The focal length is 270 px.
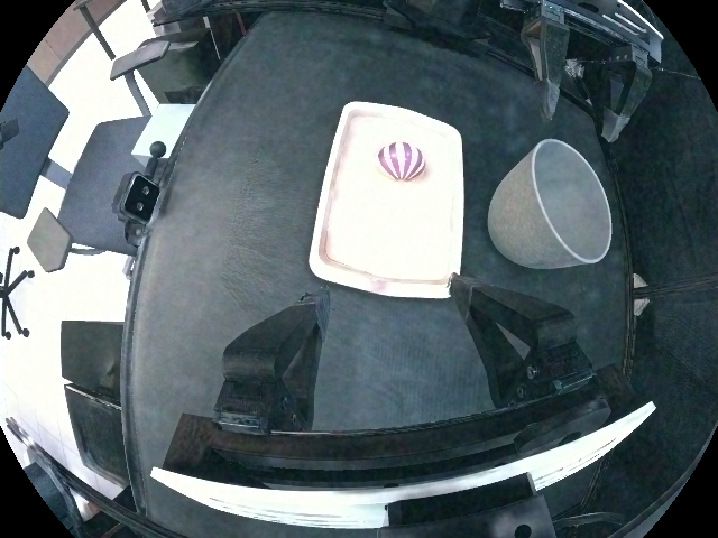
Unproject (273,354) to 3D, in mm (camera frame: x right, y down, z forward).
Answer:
(-26, 26, 77)

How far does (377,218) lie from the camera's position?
0.874 ft

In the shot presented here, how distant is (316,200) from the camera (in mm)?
264

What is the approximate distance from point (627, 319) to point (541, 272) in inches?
10.23

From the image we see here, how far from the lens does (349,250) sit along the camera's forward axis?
0.849ft

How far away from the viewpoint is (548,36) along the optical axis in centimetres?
9.9

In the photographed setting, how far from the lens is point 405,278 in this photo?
26.0 cm

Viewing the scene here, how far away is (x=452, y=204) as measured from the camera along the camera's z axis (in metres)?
0.280

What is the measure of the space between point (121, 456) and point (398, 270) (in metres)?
0.789

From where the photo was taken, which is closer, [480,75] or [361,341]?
[361,341]

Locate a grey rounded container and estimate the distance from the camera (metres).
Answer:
[572,223], 0.241 metres

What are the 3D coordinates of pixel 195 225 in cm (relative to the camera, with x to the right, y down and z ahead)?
(-17.0, -4.5, 24.3)

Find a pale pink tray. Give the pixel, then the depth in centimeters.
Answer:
[410,231], 26.8 centimeters

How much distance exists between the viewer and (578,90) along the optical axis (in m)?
0.409

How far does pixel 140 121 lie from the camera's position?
56.9 cm

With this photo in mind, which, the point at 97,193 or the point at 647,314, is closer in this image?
the point at 647,314

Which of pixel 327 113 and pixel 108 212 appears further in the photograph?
pixel 108 212

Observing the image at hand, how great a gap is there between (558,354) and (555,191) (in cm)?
27.3

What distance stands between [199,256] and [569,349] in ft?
0.954
